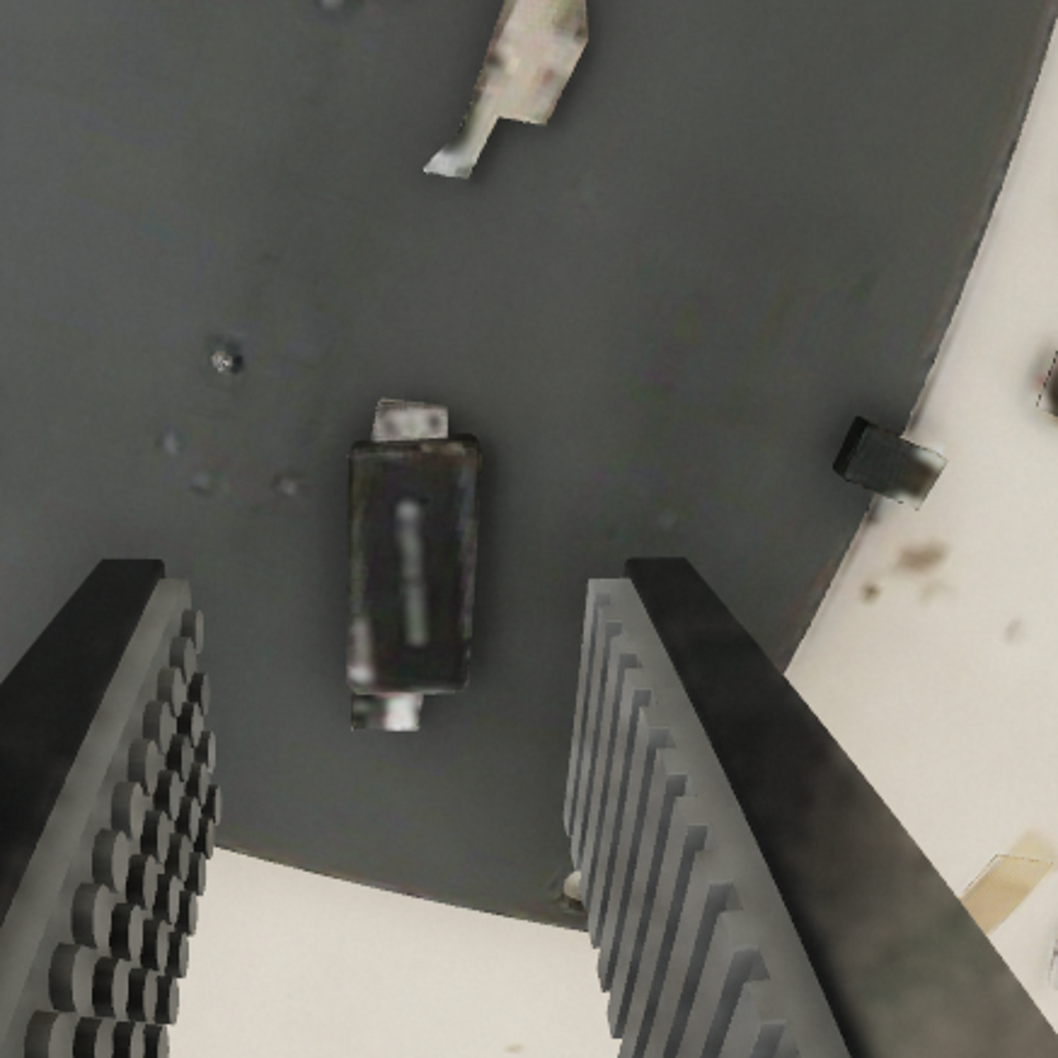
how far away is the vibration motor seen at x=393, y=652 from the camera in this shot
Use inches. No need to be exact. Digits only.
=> 4
